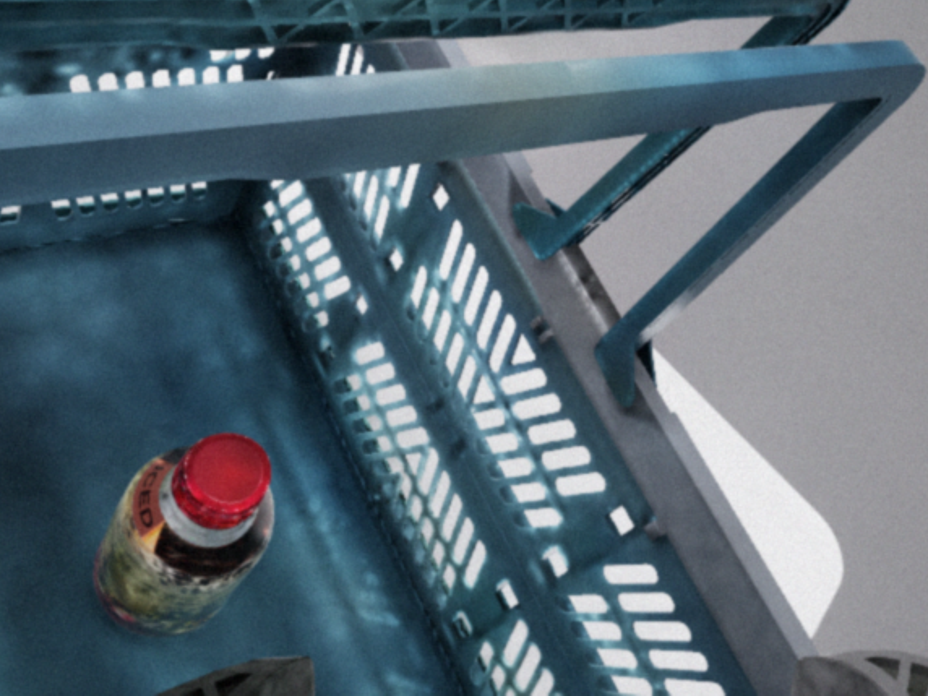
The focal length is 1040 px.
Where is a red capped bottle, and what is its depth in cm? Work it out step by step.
Position in the image: (148, 549)
Opposite edges: (115, 512), (239, 583)
Apparent span = √((239 − 115)² + (583 − 512)²) = 143 px
Actual span ≈ 6.1 cm
Depth = focal length × actual span / apparent span = 1040 × 6.1 / 143 = 44.4 cm
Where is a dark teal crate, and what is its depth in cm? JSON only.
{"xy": [138, 322], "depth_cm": 58.8}
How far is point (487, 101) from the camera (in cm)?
19.8
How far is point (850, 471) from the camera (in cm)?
198.0
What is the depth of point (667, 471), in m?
0.410
